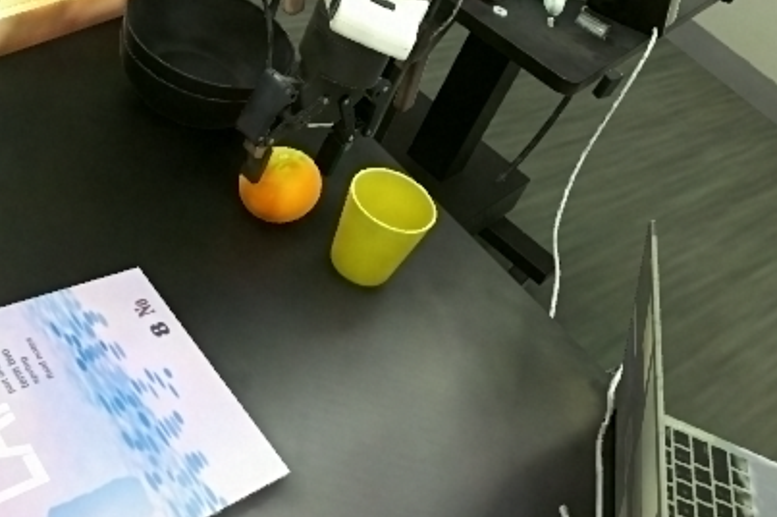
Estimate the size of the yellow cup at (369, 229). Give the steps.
Real size ≈ 10.3 cm
Endpoints: (336, 270), (411, 179)
Apparent size = √((411 - 336)² + (270 - 179)²) = 118 px
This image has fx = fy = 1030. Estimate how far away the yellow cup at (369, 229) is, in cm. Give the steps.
Distance from the camera = focal length · real size / apparent size = 1030 · 10.3 / 118 = 89.9 cm
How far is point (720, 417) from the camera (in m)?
2.080
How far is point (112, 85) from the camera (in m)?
0.993
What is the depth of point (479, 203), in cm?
200.2
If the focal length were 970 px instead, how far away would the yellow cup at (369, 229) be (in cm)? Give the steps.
Distance from the camera = focal length · real size / apparent size = 970 · 10.3 / 118 = 84.7 cm
